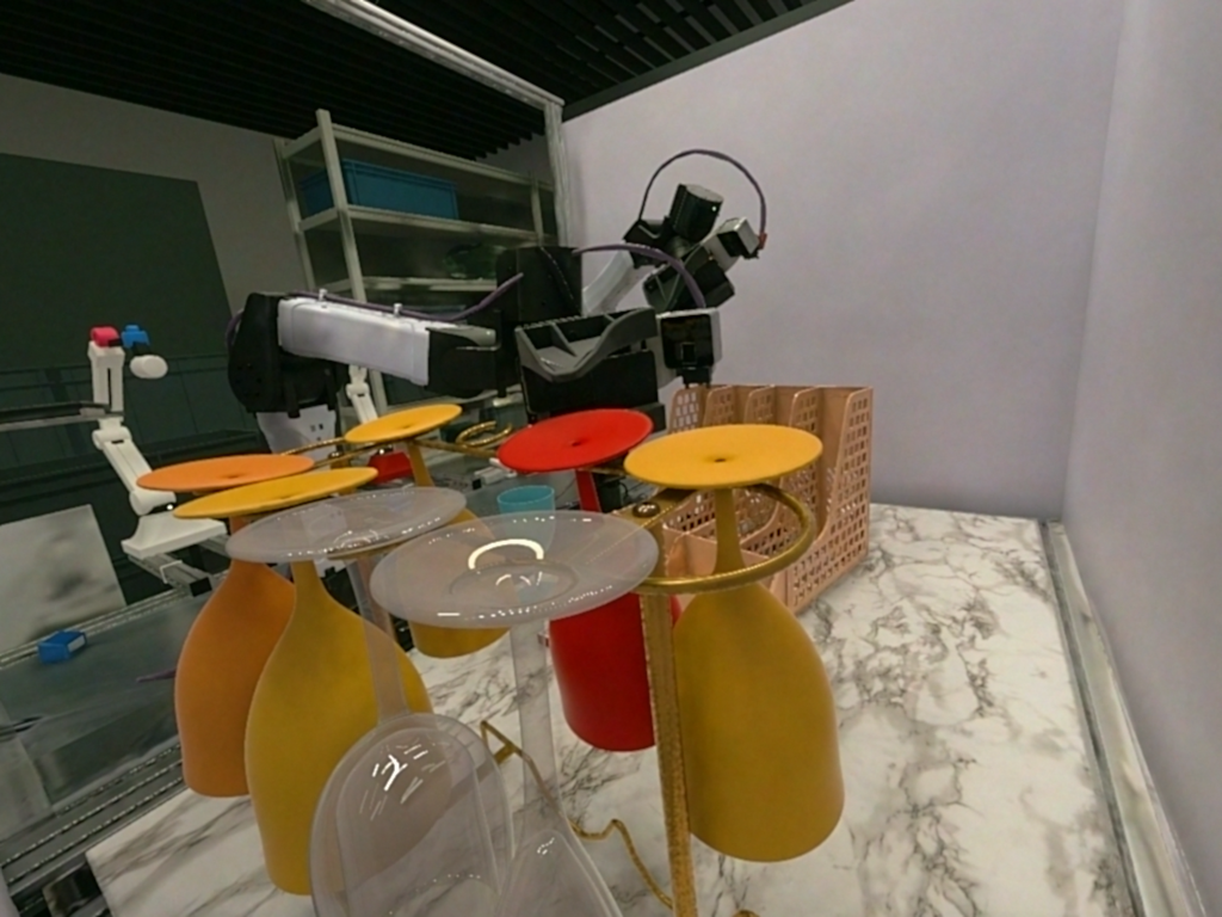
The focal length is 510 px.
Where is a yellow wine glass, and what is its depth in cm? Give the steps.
Position in the image: (392, 431)
Endpoints: (345, 438), (461, 409)
Size in pixels = √((461 − 345)² + (438 − 409)²) = 120 px
True size ≈ 7.5 cm
Depth = focal length × true size ÷ size in pixels = 510 × 7.5 ÷ 120 = 31.9 cm
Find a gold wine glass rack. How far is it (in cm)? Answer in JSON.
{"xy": [676, 789], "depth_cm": 19.7}
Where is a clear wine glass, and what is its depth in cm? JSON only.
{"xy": [506, 586], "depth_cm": 11.3}
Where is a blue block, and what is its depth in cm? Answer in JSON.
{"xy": [51, 652], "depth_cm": 74.5}
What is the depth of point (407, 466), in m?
1.547
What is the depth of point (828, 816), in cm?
21.6
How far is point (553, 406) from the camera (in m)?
0.367
